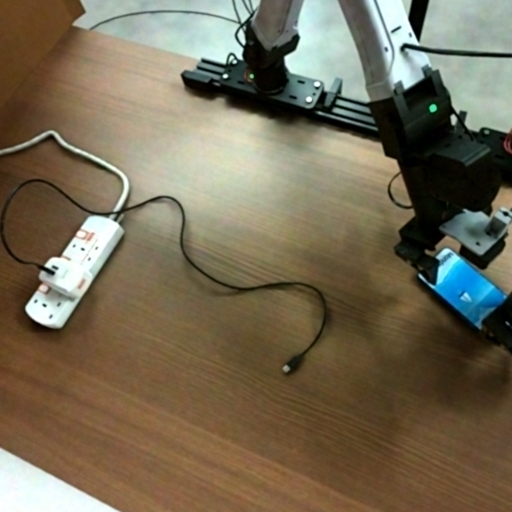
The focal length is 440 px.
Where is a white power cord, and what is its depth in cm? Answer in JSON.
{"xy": [103, 164], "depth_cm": 83.5}
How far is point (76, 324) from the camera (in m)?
0.726
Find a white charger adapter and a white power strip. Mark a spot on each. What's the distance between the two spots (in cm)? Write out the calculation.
White charger adapter: pixel (71, 286), depth ≈ 68.7 cm
White power strip: pixel (87, 244), depth ≈ 75.2 cm
Offset in the image plane ≈ 7.1 cm
Depth offset = 75.2 − 68.7 = 6.5 cm
Total distance = √(offset in the image plane² + depth offset²) = √(7.1² + 6.5²) = 9.6 cm
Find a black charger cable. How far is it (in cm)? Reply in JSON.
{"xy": [219, 282], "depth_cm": 71.8}
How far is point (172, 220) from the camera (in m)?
0.789
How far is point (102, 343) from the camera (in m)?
0.710
